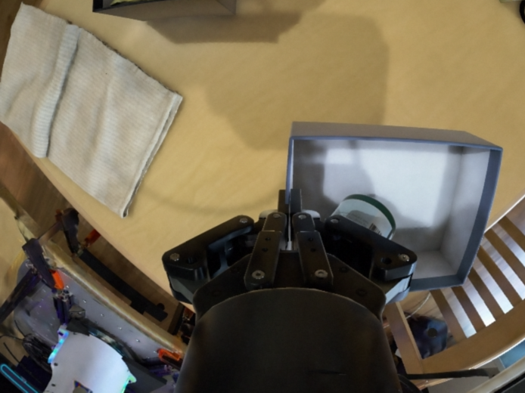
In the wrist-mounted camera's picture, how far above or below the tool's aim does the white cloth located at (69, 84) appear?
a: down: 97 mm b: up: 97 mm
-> b
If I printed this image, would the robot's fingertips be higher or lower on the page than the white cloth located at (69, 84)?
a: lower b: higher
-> a
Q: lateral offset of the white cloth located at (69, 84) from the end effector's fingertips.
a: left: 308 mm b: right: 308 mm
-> a
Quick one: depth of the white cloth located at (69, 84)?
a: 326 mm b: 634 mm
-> a
